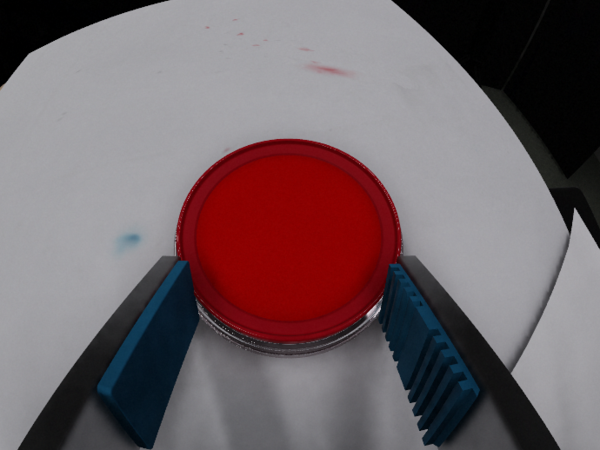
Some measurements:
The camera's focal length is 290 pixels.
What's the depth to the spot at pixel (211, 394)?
around 7.9 centimeters

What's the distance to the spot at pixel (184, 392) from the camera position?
around 7.8 centimeters

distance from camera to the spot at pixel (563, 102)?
around 101.7 centimeters

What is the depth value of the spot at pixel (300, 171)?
around 10.2 centimeters

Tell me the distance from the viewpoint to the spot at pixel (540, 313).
around 9.4 centimeters

